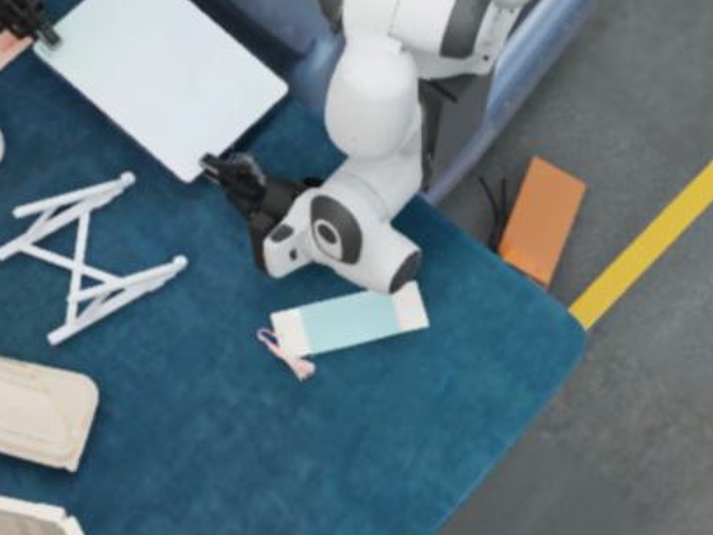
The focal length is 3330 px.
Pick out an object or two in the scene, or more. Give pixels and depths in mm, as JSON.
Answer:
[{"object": "small white magnetic whiteboard", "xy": [153, 44], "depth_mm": 4556}, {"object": "folding stand", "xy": [95, 309], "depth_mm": 4512}, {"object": "orange rectangular block", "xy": [552, 209], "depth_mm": 5321}]

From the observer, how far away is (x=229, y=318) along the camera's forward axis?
4526mm

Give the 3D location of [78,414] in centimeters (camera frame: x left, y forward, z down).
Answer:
(37.1, 443.2, 19.7)

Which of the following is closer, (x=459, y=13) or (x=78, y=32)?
(x=459, y=13)

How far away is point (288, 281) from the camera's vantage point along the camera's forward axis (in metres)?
4.543

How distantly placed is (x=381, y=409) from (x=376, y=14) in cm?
72.8

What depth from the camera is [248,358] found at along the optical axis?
451.2 centimetres

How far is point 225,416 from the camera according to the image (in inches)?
176.73

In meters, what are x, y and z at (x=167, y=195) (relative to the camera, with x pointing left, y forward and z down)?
(0.259, 4.571, -0.099)

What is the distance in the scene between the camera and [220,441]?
448.0cm

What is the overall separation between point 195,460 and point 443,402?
0.344 metres

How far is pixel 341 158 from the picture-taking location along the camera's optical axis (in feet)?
15.070

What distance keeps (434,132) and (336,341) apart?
0.405 meters

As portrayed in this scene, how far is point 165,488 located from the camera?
4459 millimetres

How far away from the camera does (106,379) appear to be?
4497 mm

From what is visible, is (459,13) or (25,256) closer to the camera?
(459,13)

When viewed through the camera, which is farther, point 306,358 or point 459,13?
point 306,358

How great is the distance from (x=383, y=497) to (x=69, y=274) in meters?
0.527
